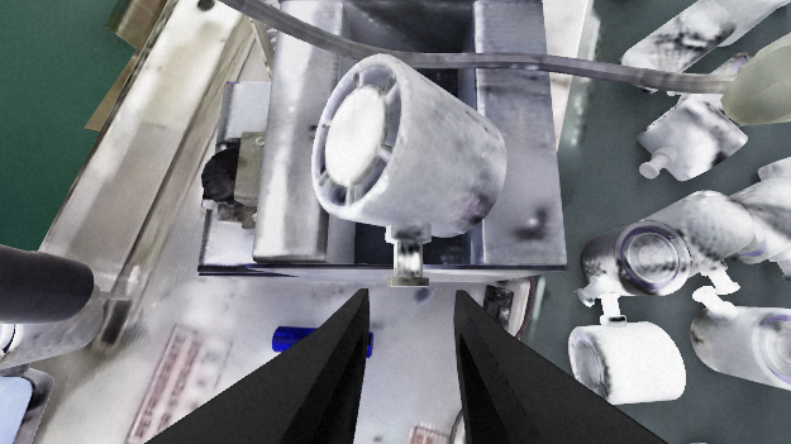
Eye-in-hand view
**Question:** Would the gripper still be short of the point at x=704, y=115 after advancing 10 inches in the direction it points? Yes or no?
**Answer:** no

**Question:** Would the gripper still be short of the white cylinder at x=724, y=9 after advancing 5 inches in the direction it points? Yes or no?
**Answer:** yes

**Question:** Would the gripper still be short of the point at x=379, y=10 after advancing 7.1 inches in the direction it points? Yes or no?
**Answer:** no

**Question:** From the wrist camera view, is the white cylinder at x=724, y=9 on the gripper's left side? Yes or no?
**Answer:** no

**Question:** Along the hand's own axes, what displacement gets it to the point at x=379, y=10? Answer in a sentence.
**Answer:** Measured from the fingertips in gripper coordinates, the point at x=379, y=10 lies 16 millimetres left, 97 millimetres up and 98 millimetres forward.

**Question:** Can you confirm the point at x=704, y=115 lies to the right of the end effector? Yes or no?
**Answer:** yes

